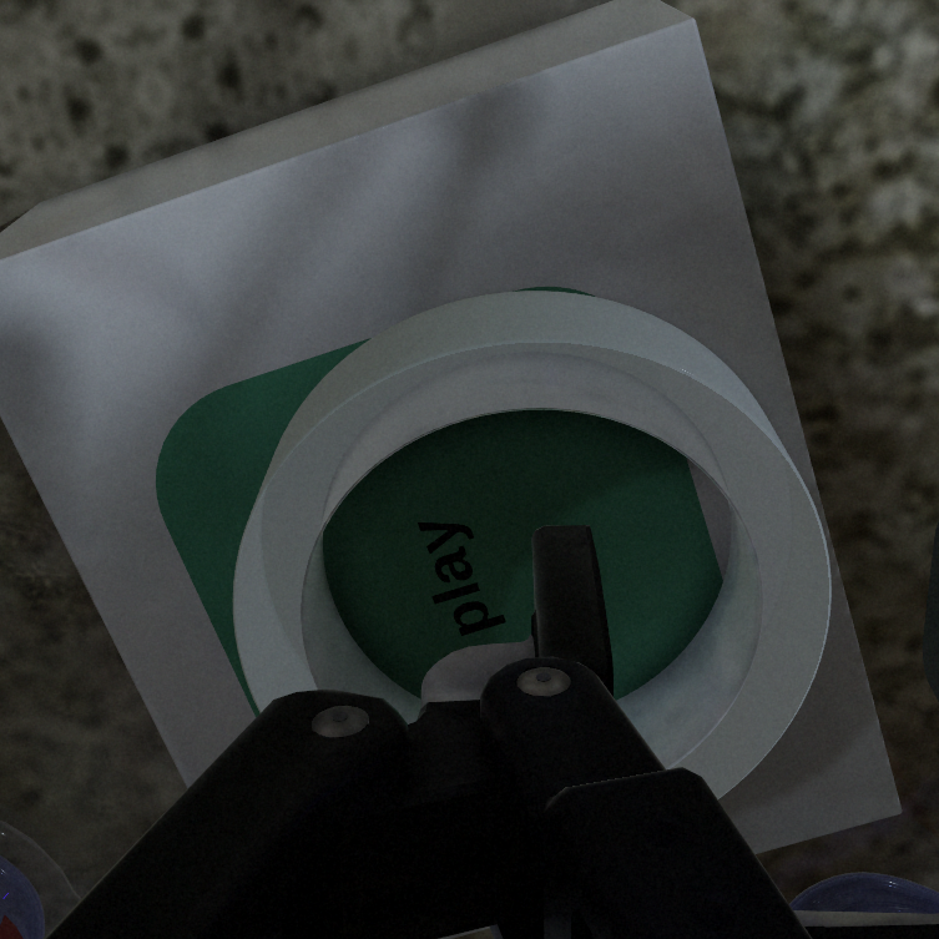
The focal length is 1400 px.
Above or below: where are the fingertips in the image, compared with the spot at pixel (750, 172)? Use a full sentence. The fingertips appear below the spot at pixel (750, 172) in the image.
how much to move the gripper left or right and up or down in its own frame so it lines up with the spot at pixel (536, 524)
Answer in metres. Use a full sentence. Aligning the claw with the spot at pixel (536, 524) in the gripper's frame takes 0.025 metres left and 0.027 metres down.
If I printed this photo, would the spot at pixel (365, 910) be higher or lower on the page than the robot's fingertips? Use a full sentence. In the photo, the spot at pixel (365, 910) appears lower than the robot's fingertips.
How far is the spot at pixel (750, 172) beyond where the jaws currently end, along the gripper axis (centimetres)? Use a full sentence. The remaining forward travel before the fingers are even with the spot at pixel (750, 172) is 14.7 centimetres.
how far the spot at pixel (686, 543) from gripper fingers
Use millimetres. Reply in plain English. Straight-line range from the fingertips to the spot at pixel (686, 543): 85 millimetres.
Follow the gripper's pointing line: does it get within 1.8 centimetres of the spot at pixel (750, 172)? no
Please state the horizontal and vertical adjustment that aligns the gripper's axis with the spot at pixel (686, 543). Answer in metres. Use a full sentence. The alignment correction needed for the spot at pixel (686, 543) in the tool frame is 0.003 metres right and 0.031 metres down.
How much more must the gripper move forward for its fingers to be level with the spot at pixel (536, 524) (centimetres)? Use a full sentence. In the pointing direction, the distance still to close between the jaws and the spot at pixel (536, 524) is 7.9 centimetres.
